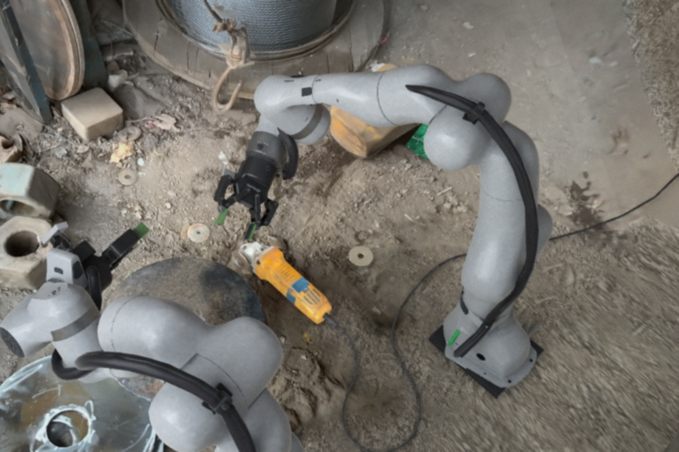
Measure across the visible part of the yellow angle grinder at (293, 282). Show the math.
True size ≈ 27.0 cm
Edges: (241, 247), (331, 309)
Apparent size = sqrt((331 - 241)^2 + (309 - 247)^2) = 109 px
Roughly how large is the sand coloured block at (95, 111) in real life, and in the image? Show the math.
True size ≈ 13.2 cm
Edges: (70, 123), (116, 103)
Apparent size = sqrt((116 - 70)^2 + (123 - 103)^2) = 50 px
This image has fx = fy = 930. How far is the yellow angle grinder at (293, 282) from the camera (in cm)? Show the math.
Distance = focal length * true size / apparent size = 930 * 27.0 / 109 = 230.4 cm
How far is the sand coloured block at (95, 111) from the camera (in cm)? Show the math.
Distance = focal length * true size / apparent size = 930 * 13.2 / 50 = 245.5 cm
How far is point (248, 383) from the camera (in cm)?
130.0
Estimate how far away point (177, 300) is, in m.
2.11
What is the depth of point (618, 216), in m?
2.39
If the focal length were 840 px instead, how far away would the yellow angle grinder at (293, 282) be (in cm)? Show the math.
Distance = focal length * true size / apparent size = 840 * 27.0 / 109 = 208.1 cm
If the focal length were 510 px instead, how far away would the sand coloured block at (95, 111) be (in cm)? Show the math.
Distance = focal length * true size / apparent size = 510 * 13.2 / 50 = 134.6 cm
